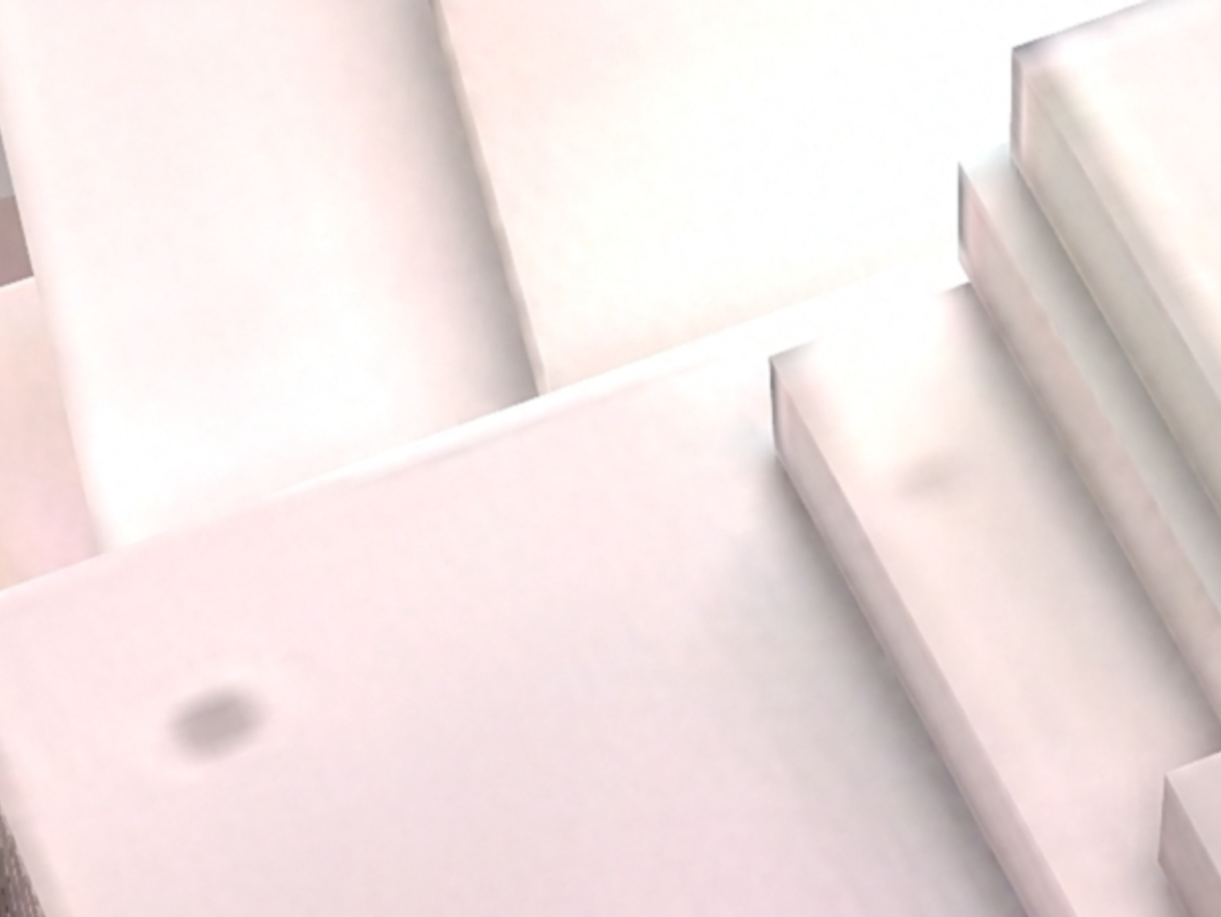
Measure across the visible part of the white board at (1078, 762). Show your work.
Physical size ≈ 2.9 cm
Edges: (976, 818), (1205, 693)
Size in pixels = √((1205 - 976)² + (818 - 693)²) = 261 px
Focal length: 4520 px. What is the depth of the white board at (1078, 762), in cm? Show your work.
Distance from the camera = focal length · physical size / size in pixels = 4520 · 2.9 / 261 = 50.2 cm
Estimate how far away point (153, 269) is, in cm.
57.6
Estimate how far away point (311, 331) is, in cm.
57.1
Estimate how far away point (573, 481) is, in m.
0.515
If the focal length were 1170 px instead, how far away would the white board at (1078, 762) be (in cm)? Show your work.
Distance from the camera = focal length · physical size / size in pixels = 1170 · 2.9 / 261 = 13.0 cm
